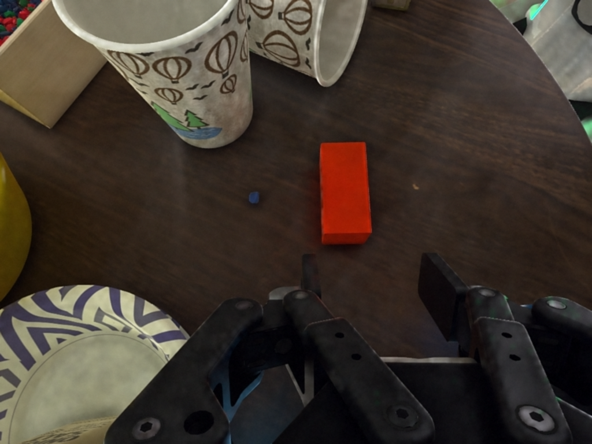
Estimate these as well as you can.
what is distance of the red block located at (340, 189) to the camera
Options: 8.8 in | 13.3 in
8.8 in

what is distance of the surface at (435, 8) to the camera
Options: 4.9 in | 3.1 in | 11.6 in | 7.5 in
11.6 in

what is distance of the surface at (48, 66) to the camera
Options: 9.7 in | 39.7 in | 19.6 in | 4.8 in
9.7 in

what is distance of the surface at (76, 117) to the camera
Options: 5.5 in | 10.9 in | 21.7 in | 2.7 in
10.9 in

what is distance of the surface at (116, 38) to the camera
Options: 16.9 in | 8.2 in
8.2 in

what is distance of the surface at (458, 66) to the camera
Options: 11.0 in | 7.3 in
11.0 in

